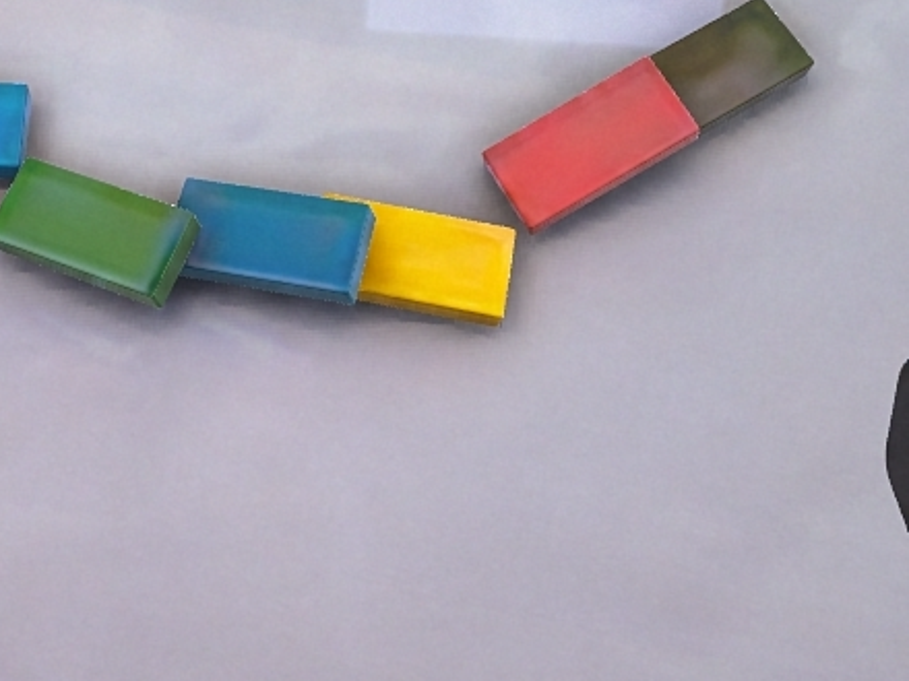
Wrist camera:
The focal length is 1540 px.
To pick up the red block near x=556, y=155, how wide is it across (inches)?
about 0.9 inches
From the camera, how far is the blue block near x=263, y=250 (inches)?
about 13.2 inches
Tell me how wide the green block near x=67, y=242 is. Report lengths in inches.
about 0.9 inches
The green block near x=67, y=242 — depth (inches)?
about 13.3 inches
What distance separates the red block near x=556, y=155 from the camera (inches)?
about 13.7 inches
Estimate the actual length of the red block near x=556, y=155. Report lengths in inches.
about 1.8 inches
